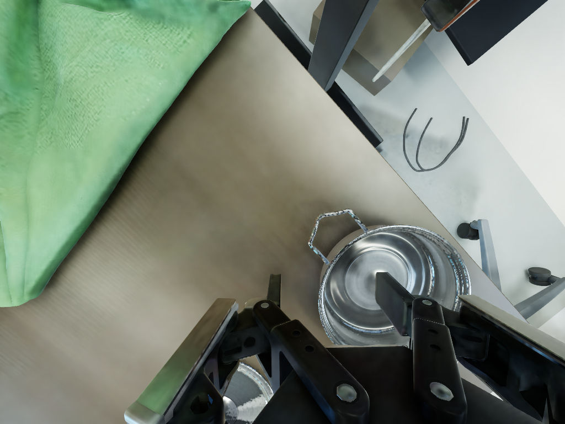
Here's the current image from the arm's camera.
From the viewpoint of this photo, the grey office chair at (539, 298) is 816 millimetres away.
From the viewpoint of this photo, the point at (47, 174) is 153 millimetres away.
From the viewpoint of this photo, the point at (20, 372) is 190 millimetres away.
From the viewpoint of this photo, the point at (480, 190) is 899 millimetres away.
